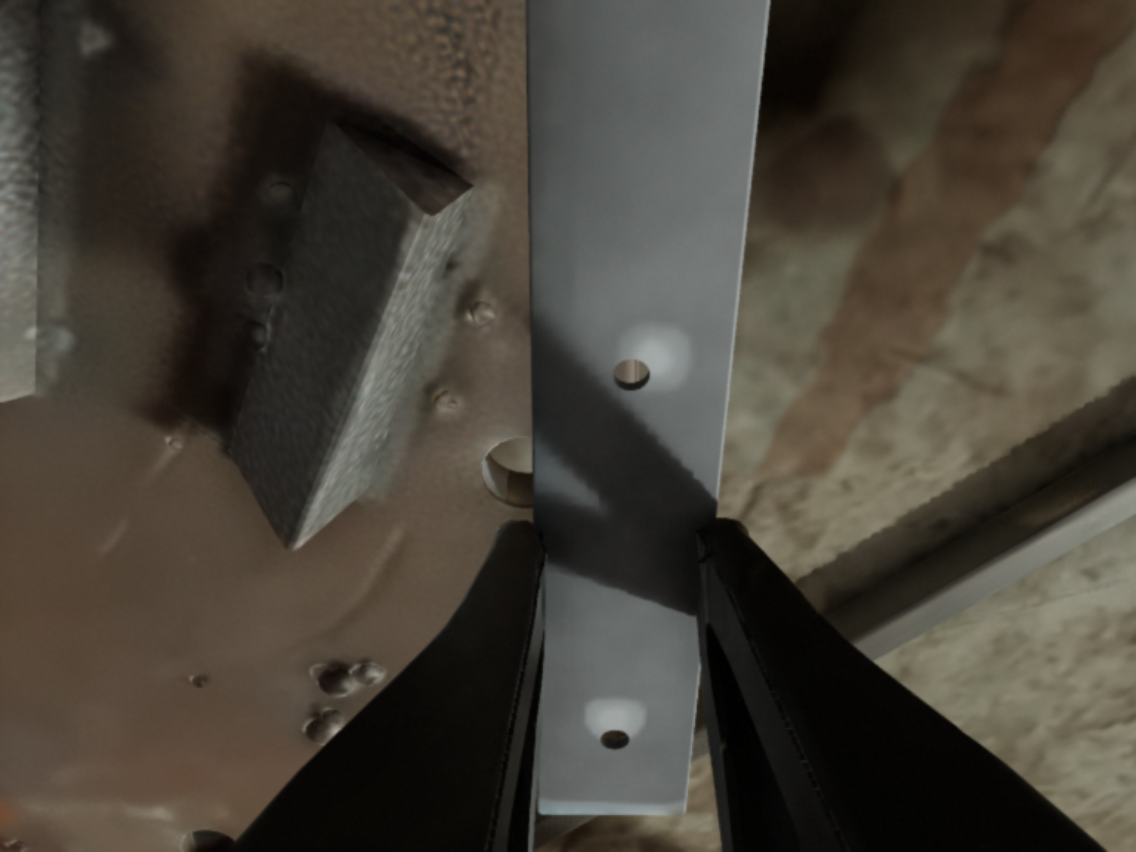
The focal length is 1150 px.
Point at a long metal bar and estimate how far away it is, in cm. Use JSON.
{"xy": [996, 549], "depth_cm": 32.2}
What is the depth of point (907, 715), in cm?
9.7
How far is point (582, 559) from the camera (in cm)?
14.5
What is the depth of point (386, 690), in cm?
10.1
